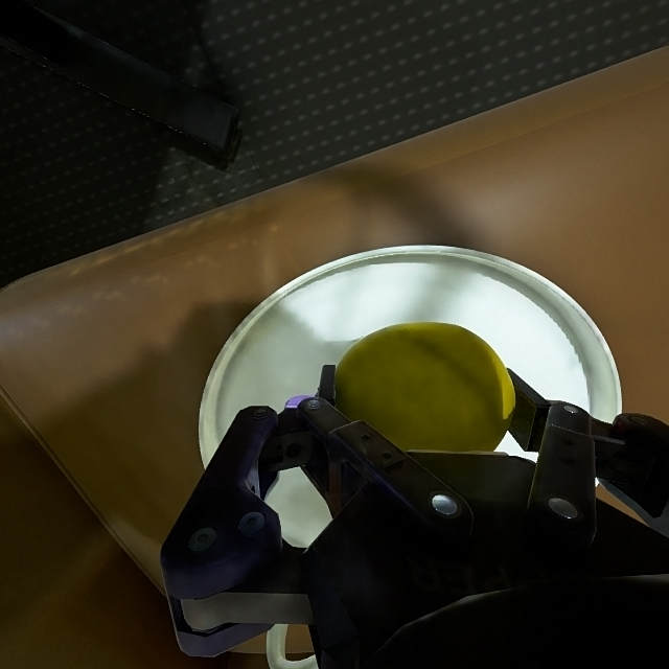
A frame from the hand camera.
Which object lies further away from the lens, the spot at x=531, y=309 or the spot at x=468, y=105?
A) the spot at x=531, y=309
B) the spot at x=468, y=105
B
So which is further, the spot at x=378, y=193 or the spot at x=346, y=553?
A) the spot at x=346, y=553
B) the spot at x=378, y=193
B
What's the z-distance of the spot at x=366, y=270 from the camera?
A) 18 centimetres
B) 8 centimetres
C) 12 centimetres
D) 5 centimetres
A
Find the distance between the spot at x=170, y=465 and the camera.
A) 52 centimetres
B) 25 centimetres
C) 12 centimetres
B
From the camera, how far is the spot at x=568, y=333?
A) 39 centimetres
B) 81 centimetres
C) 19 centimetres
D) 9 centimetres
C
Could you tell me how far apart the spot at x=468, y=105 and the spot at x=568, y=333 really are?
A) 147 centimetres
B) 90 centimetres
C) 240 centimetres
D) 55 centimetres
D
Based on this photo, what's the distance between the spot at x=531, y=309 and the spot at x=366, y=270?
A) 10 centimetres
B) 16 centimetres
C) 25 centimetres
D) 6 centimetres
A
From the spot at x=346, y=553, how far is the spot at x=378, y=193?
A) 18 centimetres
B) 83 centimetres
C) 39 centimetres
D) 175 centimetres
A
